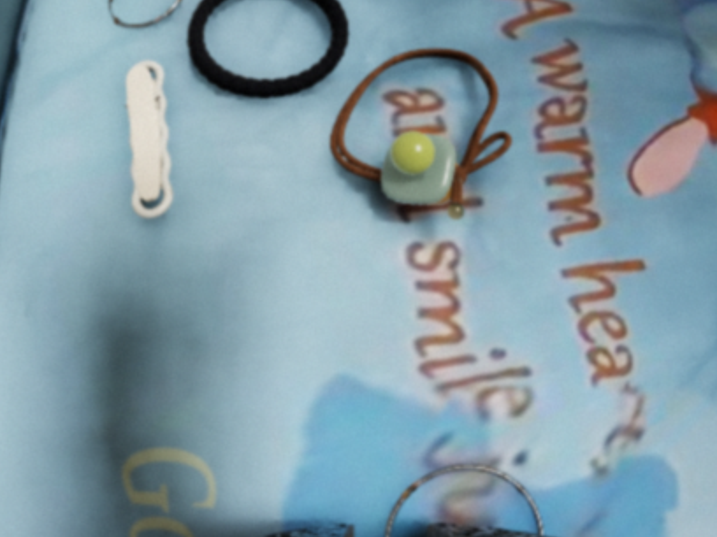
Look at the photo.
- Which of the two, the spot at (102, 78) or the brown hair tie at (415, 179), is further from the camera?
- The spot at (102, 78).
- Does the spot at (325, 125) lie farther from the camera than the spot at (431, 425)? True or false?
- True.
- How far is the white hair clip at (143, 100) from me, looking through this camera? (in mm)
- 168 mm.
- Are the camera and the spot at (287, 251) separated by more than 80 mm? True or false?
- True.
